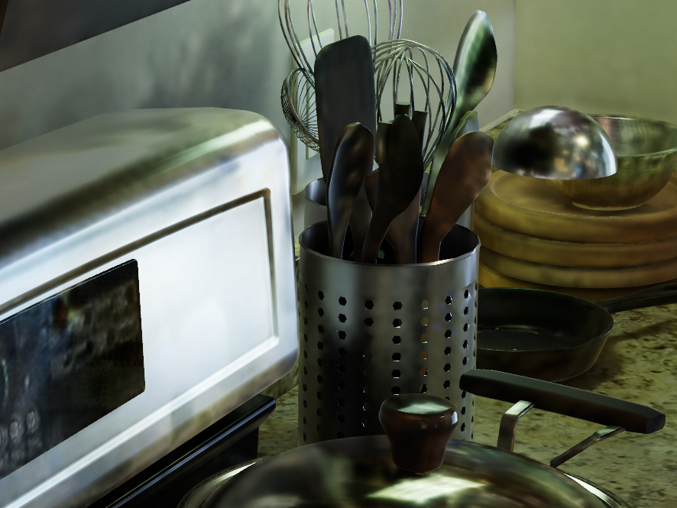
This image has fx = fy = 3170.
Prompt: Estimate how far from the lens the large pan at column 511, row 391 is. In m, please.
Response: 2.00 m

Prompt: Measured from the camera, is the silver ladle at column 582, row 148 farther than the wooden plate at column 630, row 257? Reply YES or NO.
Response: NO

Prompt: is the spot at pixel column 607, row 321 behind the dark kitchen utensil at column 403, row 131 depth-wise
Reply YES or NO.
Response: YES

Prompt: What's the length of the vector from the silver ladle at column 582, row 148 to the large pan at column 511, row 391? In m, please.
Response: 0.25 m

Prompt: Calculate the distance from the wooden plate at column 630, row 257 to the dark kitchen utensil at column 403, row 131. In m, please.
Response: 0.61 m

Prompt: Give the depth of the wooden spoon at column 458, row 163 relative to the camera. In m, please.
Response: 2.16 m

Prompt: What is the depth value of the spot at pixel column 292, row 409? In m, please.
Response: 2.33 m

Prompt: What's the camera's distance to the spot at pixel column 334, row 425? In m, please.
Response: 2.10 m

